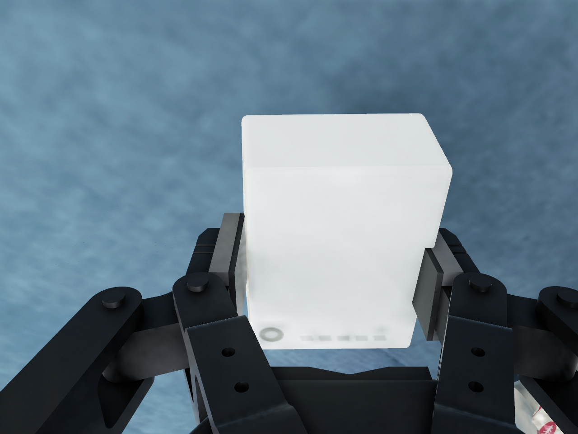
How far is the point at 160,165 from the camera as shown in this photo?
245 millimetres

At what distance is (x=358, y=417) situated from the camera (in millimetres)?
85

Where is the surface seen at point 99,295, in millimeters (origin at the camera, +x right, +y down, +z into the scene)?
(-44, 18, 115)

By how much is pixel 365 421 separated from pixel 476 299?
0.045 m

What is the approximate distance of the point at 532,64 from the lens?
211 millimetres

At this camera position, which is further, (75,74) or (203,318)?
(75,74)

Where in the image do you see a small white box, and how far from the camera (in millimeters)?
[308, 251], 137 millimeters

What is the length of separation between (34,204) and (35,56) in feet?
0.273

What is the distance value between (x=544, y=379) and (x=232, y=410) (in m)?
0.079

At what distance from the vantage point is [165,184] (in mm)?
252

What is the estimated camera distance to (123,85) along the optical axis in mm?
219

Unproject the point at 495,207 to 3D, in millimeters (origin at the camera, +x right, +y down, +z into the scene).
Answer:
(107, -5, 259)

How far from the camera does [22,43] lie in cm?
20.8

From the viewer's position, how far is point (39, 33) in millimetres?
205

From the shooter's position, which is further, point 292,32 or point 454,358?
point 292,32

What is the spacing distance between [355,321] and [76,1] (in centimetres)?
16.3

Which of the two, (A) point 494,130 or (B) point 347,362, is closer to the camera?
(A) point 494,130

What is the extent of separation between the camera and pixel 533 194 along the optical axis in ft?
0.831
